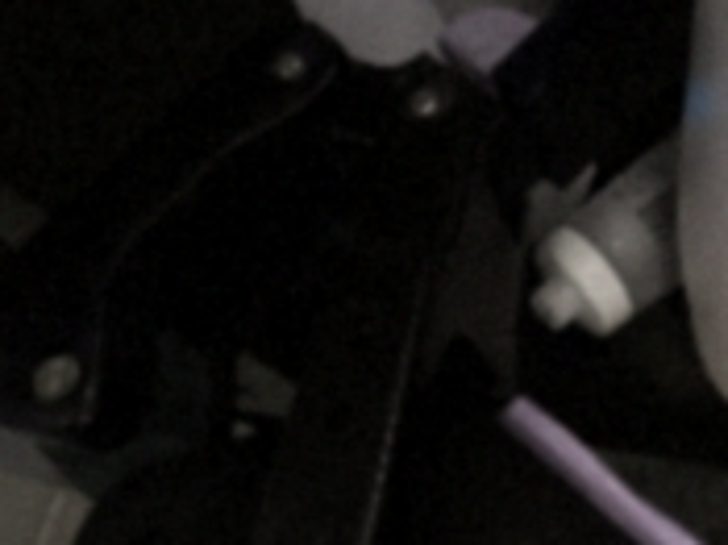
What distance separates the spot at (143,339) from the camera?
110 mm
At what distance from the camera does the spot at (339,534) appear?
79 mm
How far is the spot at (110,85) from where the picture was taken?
163 mm
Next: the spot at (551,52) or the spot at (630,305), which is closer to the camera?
the spot at (551,52)
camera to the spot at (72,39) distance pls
156 mm
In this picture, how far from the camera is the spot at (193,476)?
94 mm
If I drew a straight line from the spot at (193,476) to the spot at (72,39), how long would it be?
87 mm
